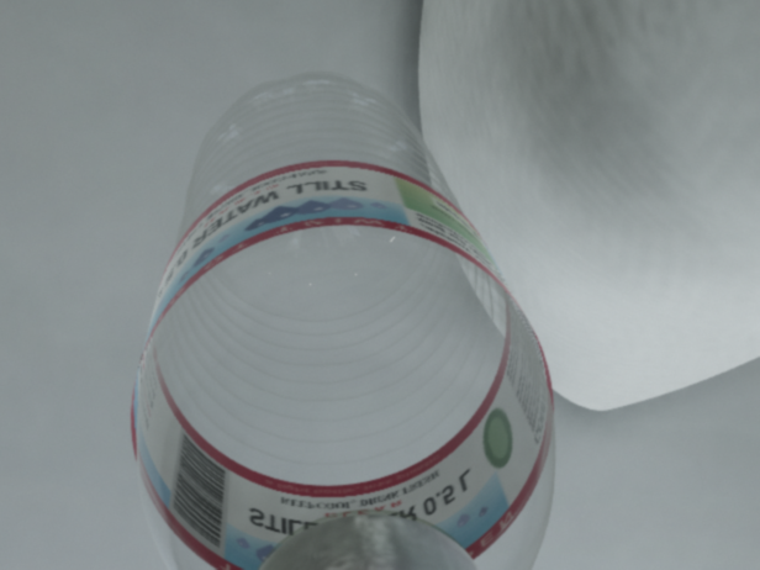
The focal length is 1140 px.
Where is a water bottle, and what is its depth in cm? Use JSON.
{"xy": [297, 347], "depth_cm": 14.2}
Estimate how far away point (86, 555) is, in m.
0.34
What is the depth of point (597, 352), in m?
0.27
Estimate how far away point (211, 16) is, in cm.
28.7
